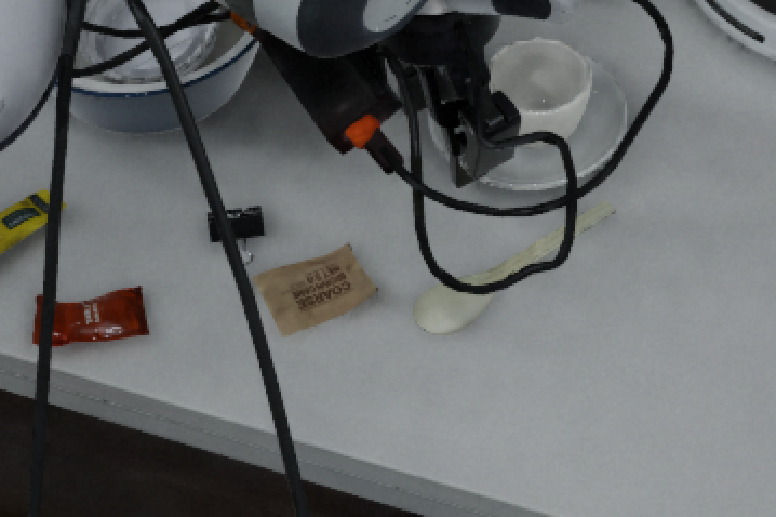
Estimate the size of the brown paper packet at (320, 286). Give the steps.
Actual span ≈ 6.0 cm
Opposite edges: (268, 307), (363, 269)
Span in the image = √((363 - 268)² + (307 - 269)²) = 102 px
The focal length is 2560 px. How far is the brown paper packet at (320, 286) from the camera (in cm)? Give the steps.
Depth = focal length · actual span / span in the image = 2560 · 6.0 / 102 = 150.6 cm
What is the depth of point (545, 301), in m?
1.487
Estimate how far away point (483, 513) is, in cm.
141.0
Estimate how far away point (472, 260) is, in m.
1.511
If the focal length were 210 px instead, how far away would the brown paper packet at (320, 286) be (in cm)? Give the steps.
Depth = focal length · actual span / span in the image = 210 · 6.0 / 102 = 12.4 cm
